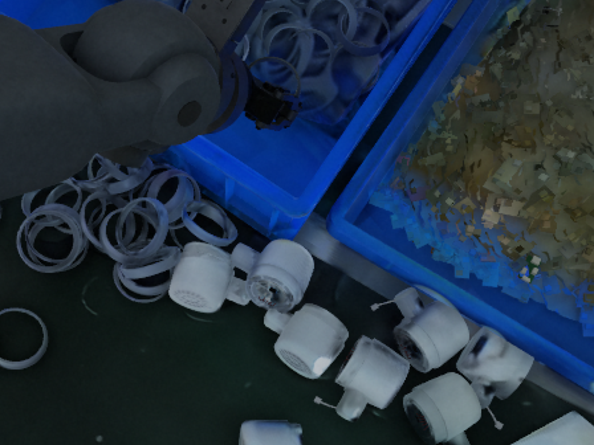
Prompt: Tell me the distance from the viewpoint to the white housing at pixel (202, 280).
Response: 30.0 in

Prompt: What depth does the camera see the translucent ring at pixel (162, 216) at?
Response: 30.3 in

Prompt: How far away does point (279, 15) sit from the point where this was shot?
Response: 36.6 in

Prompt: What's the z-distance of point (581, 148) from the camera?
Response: 35.0 in

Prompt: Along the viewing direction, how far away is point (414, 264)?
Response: 30.7 in

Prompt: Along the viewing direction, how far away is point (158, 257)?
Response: 31.9 in

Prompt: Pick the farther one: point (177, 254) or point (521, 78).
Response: point (521, 78)

